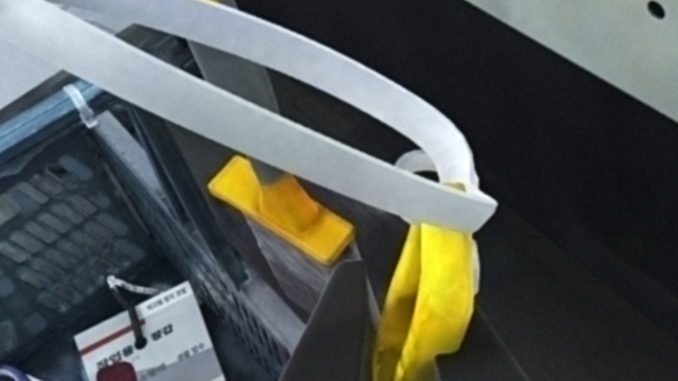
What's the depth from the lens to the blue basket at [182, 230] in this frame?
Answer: about 47.2 cm
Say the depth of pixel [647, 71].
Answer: about 27.4 cm
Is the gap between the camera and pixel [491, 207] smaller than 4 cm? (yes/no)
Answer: no
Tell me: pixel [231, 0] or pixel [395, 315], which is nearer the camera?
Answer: pixel [395, 315]
